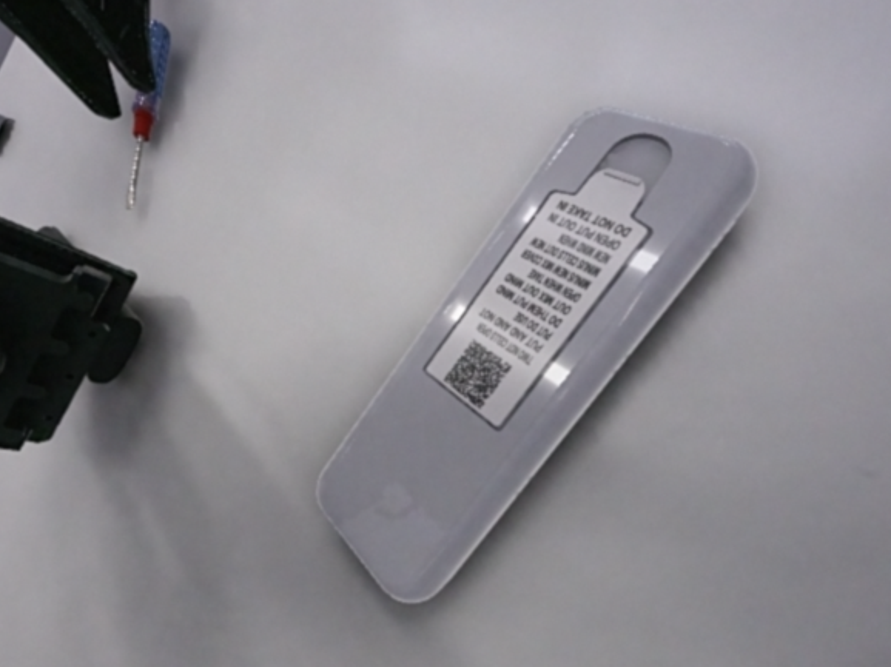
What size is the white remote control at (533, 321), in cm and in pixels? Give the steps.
Actual size ≈ 12.6 cm
Endpoints: (353, 549), (689, 126)
Size in pixels = √((689 − 353)² + (549 − 126)²) = 540 px
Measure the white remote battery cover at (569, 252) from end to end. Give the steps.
Actual size ≈ 6.3 cm
Endpoints: (459, 397), (629, 175)
Size in pixels = √((629 − 459)² + (397 − 175)²) = 280 px
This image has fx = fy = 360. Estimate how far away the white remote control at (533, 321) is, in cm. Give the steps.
Distance from the camera = focal length × actual size ÷ size in pixels = 360 × 12.6 ÷ 540 = 8.4 cm
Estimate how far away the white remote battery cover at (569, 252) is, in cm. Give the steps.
Distance from the camera = focal length × actual size ÷ size in pixels = 360 × 6.3 ÷ 280 = 8.1 cm
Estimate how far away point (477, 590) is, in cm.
9.7
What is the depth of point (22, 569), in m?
0.202
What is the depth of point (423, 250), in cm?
12.4
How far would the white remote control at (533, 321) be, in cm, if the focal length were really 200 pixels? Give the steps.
Distance from the camera = focal length × actual size ÷ size in pixels = 200 × 12.6 ÷ 540 = 4.7 cm
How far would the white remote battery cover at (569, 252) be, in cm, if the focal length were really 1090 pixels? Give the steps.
Distance from the camera = focal length × actual size ÷ size in pixels = 1090 × 6.3 ÷ 280 = 24.5 cm
